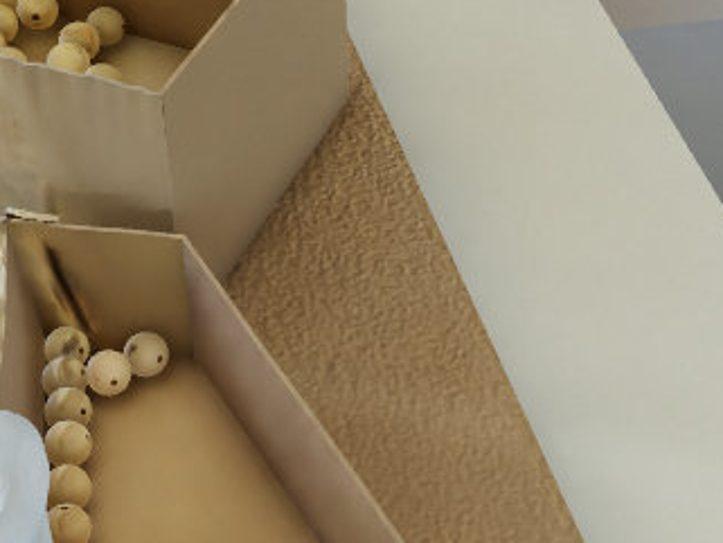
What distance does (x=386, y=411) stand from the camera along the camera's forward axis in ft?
3.04

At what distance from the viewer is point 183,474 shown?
2.864 ft

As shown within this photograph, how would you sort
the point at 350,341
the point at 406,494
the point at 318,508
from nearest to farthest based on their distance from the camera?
the point at 318,508 < the point at 406,494 < the point at 350,341

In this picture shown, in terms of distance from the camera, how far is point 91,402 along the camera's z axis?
912 mm

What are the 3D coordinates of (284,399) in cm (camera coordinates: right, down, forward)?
(-3.6, 6.1, 80.8)

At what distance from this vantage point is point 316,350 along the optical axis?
37.88 inches

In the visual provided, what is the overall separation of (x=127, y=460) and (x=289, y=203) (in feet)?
0.79

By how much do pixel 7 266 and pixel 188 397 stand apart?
0.395 feet

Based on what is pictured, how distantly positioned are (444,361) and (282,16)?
22.5 cm

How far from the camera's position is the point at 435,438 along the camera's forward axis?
911 millimetres

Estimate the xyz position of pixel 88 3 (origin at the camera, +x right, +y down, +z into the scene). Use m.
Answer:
(-0.192, -0.189, 1.187)

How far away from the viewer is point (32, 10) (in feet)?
3.86

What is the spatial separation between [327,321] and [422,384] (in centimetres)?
7.4

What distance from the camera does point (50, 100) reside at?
2.922ft

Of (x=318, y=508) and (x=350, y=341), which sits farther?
(x=350, y=341)

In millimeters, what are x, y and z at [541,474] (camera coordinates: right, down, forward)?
(95, 107, 891)

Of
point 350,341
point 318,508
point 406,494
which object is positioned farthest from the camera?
point 350,341

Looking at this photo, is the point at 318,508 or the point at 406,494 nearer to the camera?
the point at 318,508

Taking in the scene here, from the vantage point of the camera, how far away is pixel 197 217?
943mm

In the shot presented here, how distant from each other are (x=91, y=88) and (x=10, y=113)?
60mm

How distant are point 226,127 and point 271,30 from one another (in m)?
0.07

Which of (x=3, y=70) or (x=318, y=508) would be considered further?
(x=3, y=70)

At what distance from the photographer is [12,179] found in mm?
941
